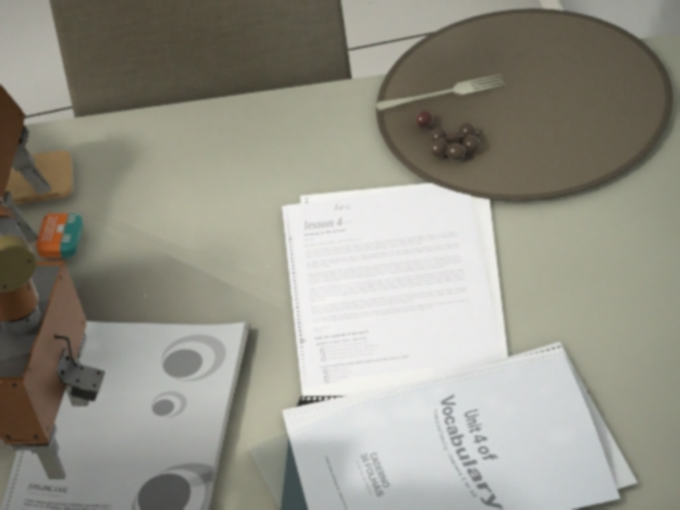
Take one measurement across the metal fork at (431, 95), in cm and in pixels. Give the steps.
True size ≈ 15.1 cm
Opposite edges: (376, 106), (502, 81)
Apparent size = √((502 − 376)² + (106 − 81)²) = 128 px
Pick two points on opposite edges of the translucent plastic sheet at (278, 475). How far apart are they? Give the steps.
True size ≈ 3.5 cm
Opposite edges: (264, 480), (297, 469)
Apparent size = √((297 − 264)² + (480 − 469)²) = 35 px
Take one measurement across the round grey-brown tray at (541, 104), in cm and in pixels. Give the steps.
True size ≈ 30.6 cm
Opposite edges: (406, 104), (671, 104)
Apparent size = 671 − 406 = 265 px
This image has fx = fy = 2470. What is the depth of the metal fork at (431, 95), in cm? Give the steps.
Distance from the camera = focal length × true size / apparent size = 2470 × 15.1 / 128 = 291.4 cm
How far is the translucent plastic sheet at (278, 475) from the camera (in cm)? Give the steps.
Distance from the camera = focal length × true size / apparent size = 2470 × 3.5 / 35 = 247.0 cm
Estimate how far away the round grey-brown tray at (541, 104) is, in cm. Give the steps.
Distance from the camera = focal length × true size / apparent size = 2470 × 30.6 / 265 = 285.2 cm
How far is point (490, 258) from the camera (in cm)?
267.4
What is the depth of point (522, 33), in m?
2.945
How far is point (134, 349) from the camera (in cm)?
262.2
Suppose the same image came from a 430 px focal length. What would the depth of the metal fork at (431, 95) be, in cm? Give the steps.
Distance from the camera = focal length × true size / apparent size = 430 × 15.1 / 128 = 50.7 cm
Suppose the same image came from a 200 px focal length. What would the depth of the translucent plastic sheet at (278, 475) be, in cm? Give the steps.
Distance from the camera = focal length × true size / apparent size = 200 × 3.5 / 35 = 20.0 cm
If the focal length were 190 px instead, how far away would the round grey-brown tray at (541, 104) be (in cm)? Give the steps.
Distance from the camera = focal length × true size / apparent size = 190 × 30.6 / 265 = 21.9 cm
